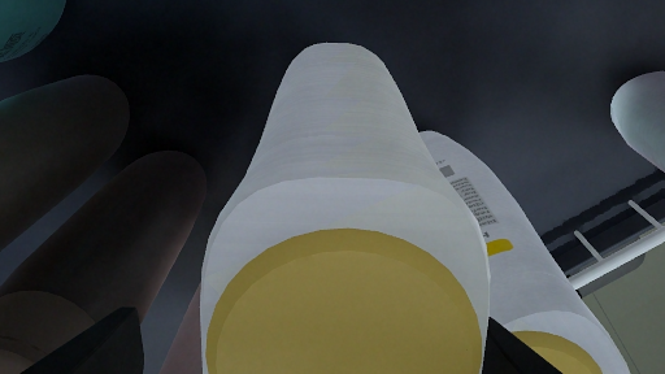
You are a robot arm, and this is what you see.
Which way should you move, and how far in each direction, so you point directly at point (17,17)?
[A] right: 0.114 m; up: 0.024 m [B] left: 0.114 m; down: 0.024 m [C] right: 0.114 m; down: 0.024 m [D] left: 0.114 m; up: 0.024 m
D
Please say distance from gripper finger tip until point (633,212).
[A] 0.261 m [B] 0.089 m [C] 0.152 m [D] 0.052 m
A
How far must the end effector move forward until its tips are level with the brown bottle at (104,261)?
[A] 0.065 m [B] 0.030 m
A
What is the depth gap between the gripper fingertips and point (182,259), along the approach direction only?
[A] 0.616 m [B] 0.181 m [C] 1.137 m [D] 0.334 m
B
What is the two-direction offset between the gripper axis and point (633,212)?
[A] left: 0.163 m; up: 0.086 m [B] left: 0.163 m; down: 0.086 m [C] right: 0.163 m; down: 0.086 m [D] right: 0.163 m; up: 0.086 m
C
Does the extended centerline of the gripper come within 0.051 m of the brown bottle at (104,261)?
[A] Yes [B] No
B
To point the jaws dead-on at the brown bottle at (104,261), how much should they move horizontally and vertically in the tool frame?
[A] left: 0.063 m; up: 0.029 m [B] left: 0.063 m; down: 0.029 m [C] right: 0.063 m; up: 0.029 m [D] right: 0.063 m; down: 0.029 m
B
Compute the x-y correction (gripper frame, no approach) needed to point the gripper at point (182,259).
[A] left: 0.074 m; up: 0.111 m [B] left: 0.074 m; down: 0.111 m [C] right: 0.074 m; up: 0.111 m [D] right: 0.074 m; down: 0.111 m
B
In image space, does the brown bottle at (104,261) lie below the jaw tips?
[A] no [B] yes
A
